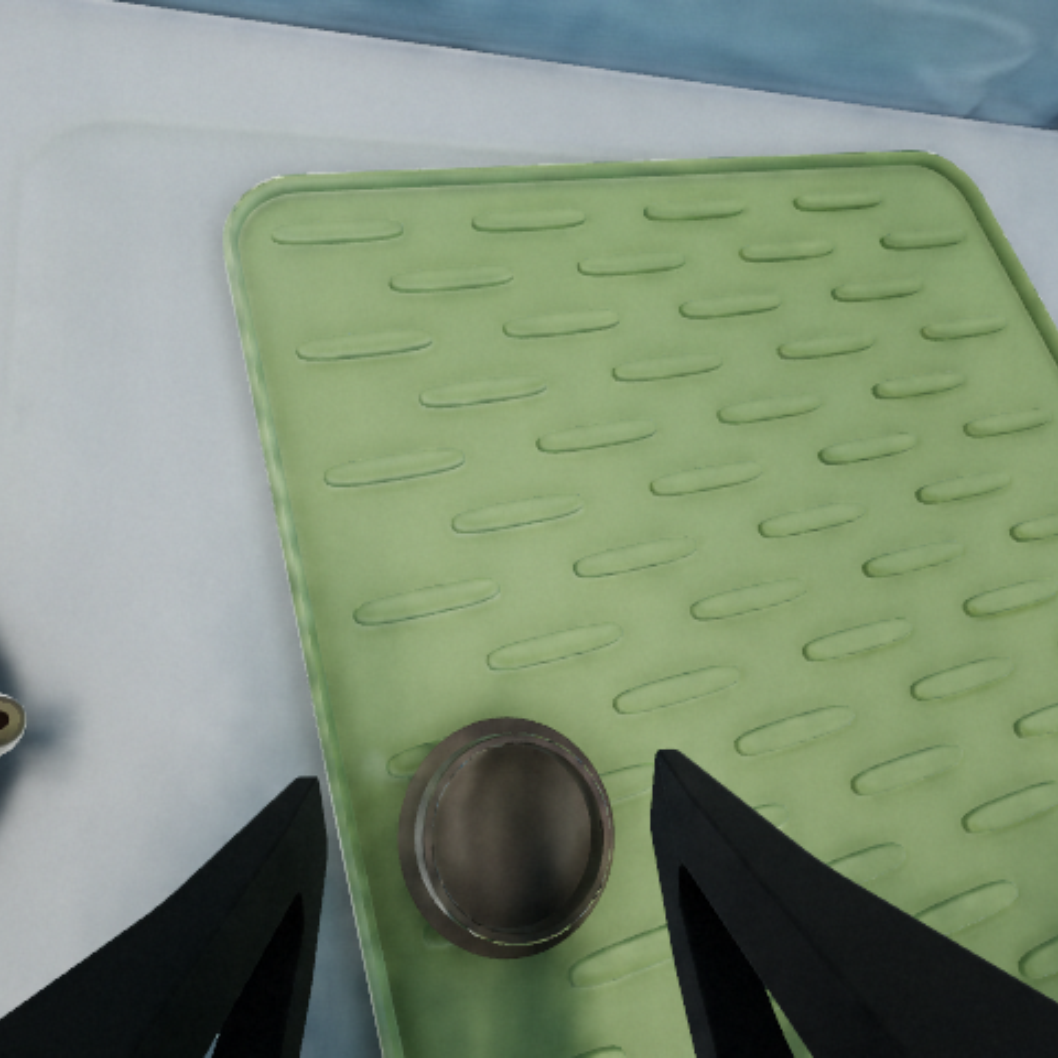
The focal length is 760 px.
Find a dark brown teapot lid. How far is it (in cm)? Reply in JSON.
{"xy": [477, 867], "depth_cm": 17.8}
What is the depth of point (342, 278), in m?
0.235
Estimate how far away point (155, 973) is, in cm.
6.2
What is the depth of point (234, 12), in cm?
27.1
